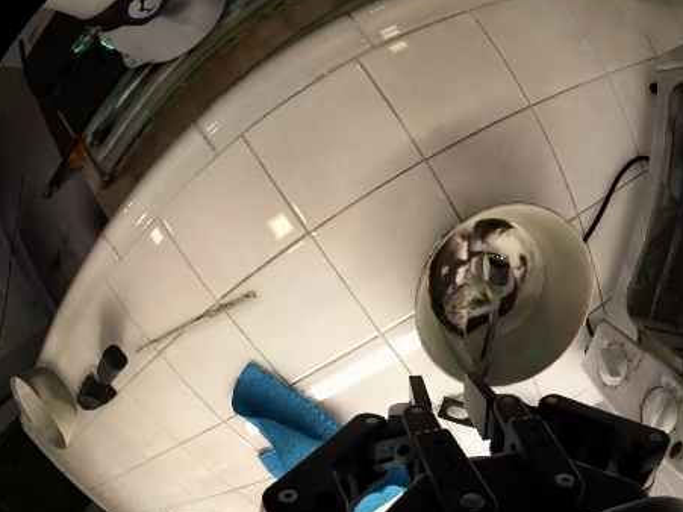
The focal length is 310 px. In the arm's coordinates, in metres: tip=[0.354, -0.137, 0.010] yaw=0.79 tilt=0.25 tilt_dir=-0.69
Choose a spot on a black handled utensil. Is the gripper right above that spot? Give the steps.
Black handled utensil: pixel (109, 371)
Spot straight below the gripper: (424, 339)
Offset right in the image: about -0.318 m
Offset up in the image: about -0.037 m
Image right, in the arm's axes = (cos(yaw), sin(yaw)) = (cos(0.79), sin(0.79)) = (0.704, 0.710)
Image up, in the arm's axes = (-sin(yaw), cos(yaw)) = (-0.710, 0.704)
Move = offset right * image right + offset up * image up = -0.318 * (0.704, 0.710) + (-0.037) * (-0.710, 0.704) = (-0.198, -0.252) m
Goal = tip + move = (0.354, -0.137) + (-0.198, -0.252) = (0.156, -0.389) m
Length of the move = sqrt((-0.198)^2 + (-0.252)^2) = 0.320 m
Lined up (within 0.02 m)? 0.320 >= 0.02, so no
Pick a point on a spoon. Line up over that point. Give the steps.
Spoon: pixel (497, 268)
Spot straight below the gripper: (424, 339)
Offset right in the image: about 0.072 m
Offset up in the image: about 0.034 m
Image right, in the arm's axes = (cos(yaw), sin(yaw)) = (cos(0.79), sin(0.79)) = (0.704, 0.710)
Image up, in the arm's axes = (-sin(yaw), cos(yaw)) = (-0.710, 0.704)
Move = offset right * image right + offset up * image up = 0.072 * (0.704, 0.710) + 0.034 * (-0.710, 0.704) = (0.027, 0.075) m
Goal = tip + move = (0.354, -0.137) + (0.027, 0.075) = (0.381, -0.062) m
Length of the move = sqrt(0.027^2 + 0.075^2) = 0.080 m
Lined up before the move (within 0.02 m)? 0.080 >= 0.02, so no
